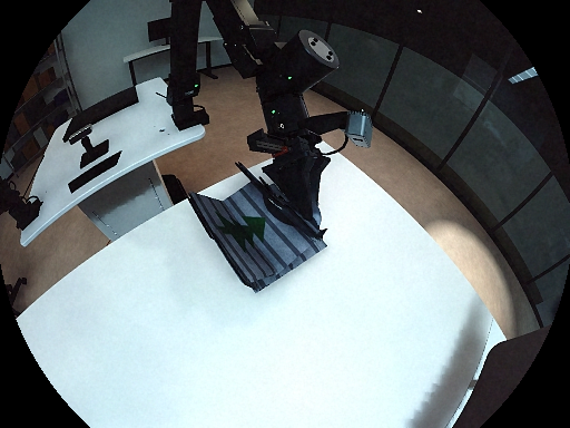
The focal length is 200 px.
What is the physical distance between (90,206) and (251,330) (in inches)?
28.18

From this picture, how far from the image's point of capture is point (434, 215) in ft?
4.902

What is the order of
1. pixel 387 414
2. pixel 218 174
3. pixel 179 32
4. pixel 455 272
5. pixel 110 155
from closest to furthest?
pixel 387 414, pixel 179 32, pixel 455 272, pixel 110 155, pixel 218 174

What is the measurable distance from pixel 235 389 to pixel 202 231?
25.1 cm

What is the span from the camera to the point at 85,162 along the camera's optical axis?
1.174 feet

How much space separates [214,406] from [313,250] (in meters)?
0.284

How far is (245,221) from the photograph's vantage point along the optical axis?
309 mm

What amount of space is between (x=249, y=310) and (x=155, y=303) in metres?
0.146

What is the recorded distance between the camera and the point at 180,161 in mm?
1439

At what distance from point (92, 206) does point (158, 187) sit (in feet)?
0.928

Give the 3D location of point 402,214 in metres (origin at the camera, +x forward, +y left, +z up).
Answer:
(0.400, -0.267, -0.001)

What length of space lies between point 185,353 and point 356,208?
0.394 m

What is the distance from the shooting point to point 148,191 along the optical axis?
64.1 centimetres

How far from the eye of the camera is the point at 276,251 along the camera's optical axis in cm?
28.7

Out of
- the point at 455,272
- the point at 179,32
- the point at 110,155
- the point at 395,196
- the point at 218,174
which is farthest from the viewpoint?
the point at 395,196

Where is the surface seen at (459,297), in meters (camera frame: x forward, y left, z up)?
(0.293, -0.385, -0.183)

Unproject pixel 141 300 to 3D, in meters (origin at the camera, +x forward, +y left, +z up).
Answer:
(0.230, 0.219, -0.132)

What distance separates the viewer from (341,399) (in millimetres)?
188

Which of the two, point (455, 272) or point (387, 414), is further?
point (455, 272)

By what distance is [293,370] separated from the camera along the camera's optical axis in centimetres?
21.2

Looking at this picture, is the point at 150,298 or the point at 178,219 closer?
the point at 150,298

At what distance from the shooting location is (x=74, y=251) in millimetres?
841

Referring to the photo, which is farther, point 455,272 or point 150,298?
point 455,272
